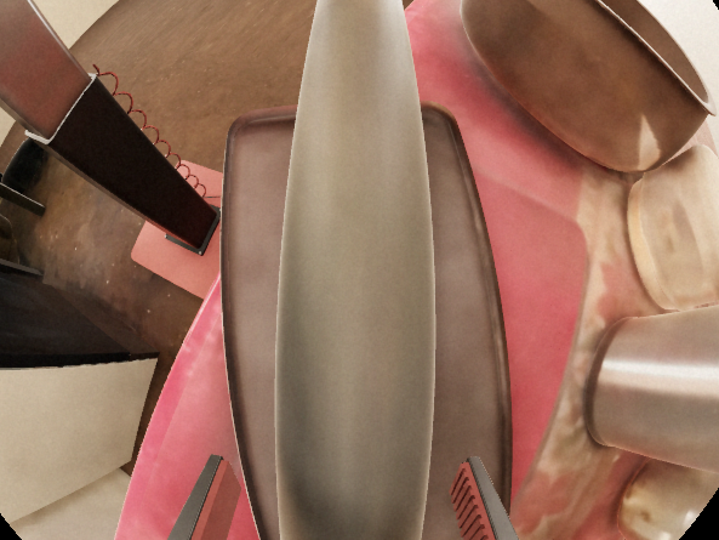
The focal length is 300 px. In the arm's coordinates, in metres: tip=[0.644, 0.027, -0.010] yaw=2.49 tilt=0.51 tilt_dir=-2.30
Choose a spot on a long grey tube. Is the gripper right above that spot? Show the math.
Long grey tube: at (347, 391)
Spot straight below the gripper: (341, 411)
Offset right in the picture ≈ 0.001 m
Offset up in the picture ≈ 0.031 m
Picture right, in the arm's axes = (cos(yaw), sin(yaw)) = (cos(2.49), sin(2.49)) = (-0.795, 0.606)
Picture up, in the arm's axes = (-sin(yaw), cos(yaw)) = (-0.606, -0.795)
Move = offset right · picture right + offset up · picture up = 0.001 · (-0.795, 0.606) + 0.031 · (-0.606, -0.795) = (-0.020, -0.024) m
Target = tip + move = (0.644, 0.027) + (-0.020, -0.024) = (0.624, 0.003) m
Distance to move = √((-0.020)² + (-0.024)²) = 0.031 m
Lined up (within 0.02 m)? 0.031 ≥ 0.02, so no
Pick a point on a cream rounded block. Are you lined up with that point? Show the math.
Cream rounded block: at (689, 202)
Spot straight below the gripper: (341, 411)
Offset right in the picture ≈ 0.326 m
Offset up in the picture ≈ 0.138 m
Picture right, in the arm's axes = (cos(yaw), sin(yaw)) = (cos(2.49), sin(2.49)) = (-0.795, 0.606)
Picture up, in the arm's axes = (-sin(yaw), cos(yaw)) = (-0.606, -0.795)
Move = offset right · picture right + offset up · picture up = 0.326 · (-0.795, 0.606) + 0.138 · (-0.606, -0.795) = (-0.343, 0.088) m
Target = tip + move = (0.644, 0.027) + (-0.343, 0.088) = (0.301, 0.115) m
Distance to move = √((-0.343)² + 0.088²) = 0.354 m
Lined up (within 0.02 m)? 0.354 ≥ 0.02, so no
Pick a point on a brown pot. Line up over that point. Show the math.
Brown pot: at (642, 117)
Spot straight below the gripper: (341, 411)
Offset right in the picture ≈ 0.265 m
Offset up in the picture ≈ 0.213 m
Picture right, in the arm's axes = (cos(yaw), sin(yaw)) = (cos(2.49), sin(2.49)) = (-0.795, 0.606)
Picture up, in the arm's axes = (-sin(yaw), cos(yaw)) = (-0.606, -0.795)
Move = offset right · picture right + offset up · picture up = 0.265 · (-0.795, 0.606) + 0.213 · (-0.606, -0.795) = (-0.340, -0.009) m
Target = tip + move = (0.644, 0.027) + (-0.340, -0.009) = (0.304, 0.018) m
Distance to move = √((-0.340)² + (-0.009)²) = 0.340 m
Lined up before moving (within 0.02 m)? 0.340 ≥ 0.02, so no
